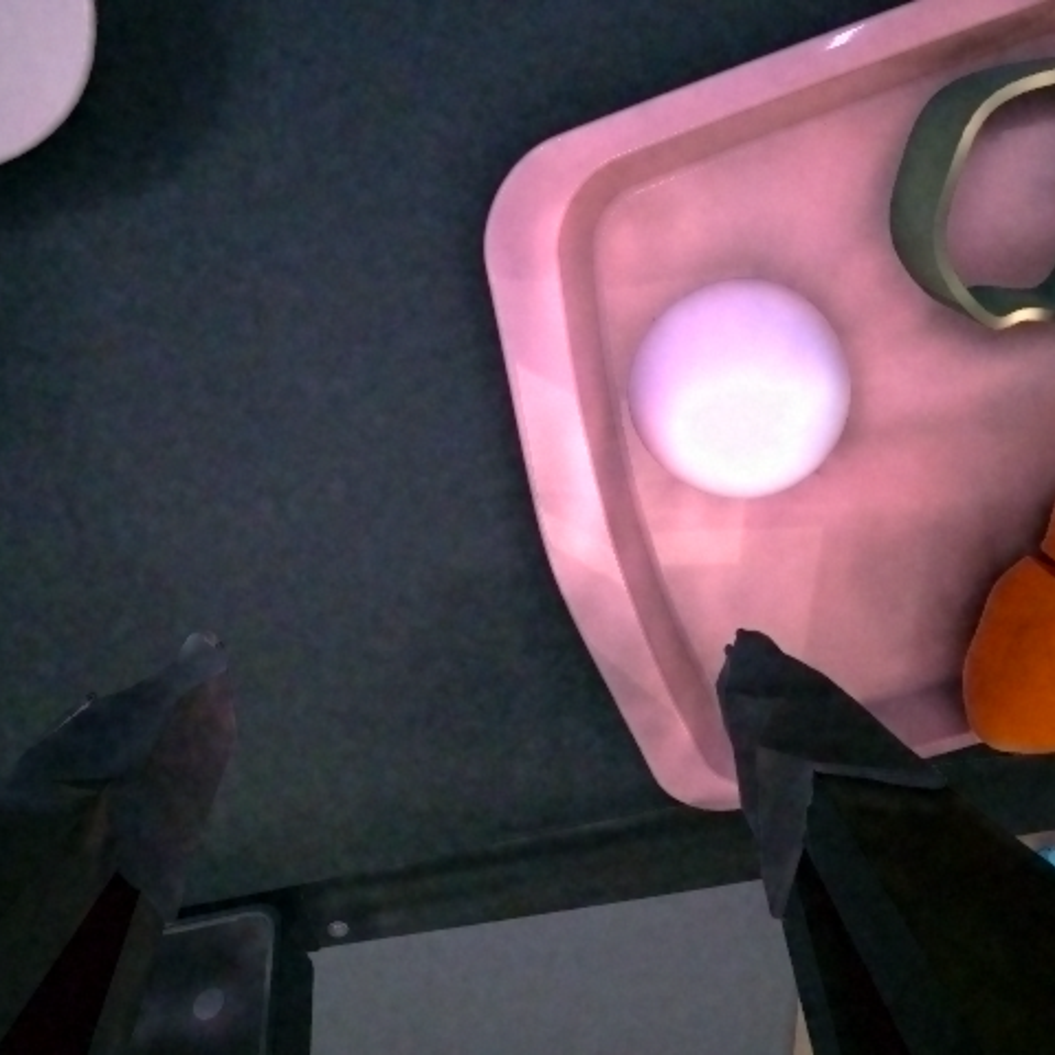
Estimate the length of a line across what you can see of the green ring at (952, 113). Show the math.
Real size ≈ 4.0 cm
Edge pixels: (1041, 59), (1041, 320)
Apparent size = 320 - 59 = 261 px
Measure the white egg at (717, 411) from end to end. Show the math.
Real size ≈ 3.8 cm
Edge pixels: (662, 467), (818, 312)
Apparent size = sqrt((818 - 662)^2 + (467 - 312)^2) = 220 px
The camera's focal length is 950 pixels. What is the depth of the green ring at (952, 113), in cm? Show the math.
Depth = focal length * real size / apparent size = 950 * 4.0 / 261 = 14.6 cm
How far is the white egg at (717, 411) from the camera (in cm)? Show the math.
Depth = focal length * real size / apparent size = 950 * 3.8 / 220 = 16.4 cm
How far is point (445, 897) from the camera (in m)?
0.238
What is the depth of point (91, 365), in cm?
17.0
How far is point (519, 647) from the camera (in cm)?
20.6
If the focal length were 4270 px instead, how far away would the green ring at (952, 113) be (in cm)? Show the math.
Depth = focal length * real size / apparent size = 4270 * 4.0 / 261 = 65.4 cm
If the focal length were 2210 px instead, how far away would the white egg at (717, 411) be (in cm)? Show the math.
Depth = focal length * real size / apparent size = 2210 * 3.8 / 220 = 38.2 cm
